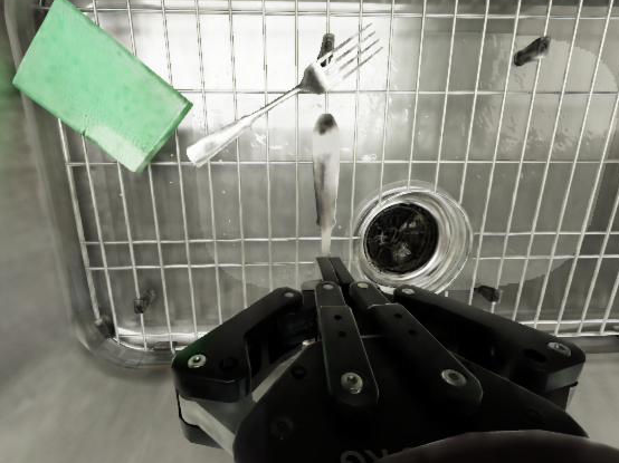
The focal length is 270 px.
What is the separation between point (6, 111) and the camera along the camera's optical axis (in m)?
0.184

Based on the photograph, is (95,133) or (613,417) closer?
(95,133)

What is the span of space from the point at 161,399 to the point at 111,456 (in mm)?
51

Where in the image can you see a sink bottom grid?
(481, 153)

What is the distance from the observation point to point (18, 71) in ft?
0.618

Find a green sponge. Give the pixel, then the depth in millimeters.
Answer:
(139,122), 209 millimeters

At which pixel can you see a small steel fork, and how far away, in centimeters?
(313, 75), 23.4 centimeters

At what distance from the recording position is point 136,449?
0.191 m

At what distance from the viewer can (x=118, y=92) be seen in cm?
20.2

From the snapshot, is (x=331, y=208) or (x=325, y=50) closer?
(x=331, y=208)

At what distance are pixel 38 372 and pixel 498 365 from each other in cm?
32.0

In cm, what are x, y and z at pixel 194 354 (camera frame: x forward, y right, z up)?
(7.9, -3.6, -3.8)

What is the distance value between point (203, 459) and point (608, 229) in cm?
43.6

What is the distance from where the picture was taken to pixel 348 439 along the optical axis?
0.061 meters

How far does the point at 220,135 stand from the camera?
22.8cm

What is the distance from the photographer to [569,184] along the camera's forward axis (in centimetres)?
29.5

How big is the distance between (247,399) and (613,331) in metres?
0.463

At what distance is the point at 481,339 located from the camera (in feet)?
0.338

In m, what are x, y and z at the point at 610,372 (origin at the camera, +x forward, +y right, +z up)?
(0.307, 0.300, -0.144)

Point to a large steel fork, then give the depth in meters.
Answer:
[329, 161], 0.172 meters

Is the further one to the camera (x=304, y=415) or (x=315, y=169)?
(x=315, y=169)
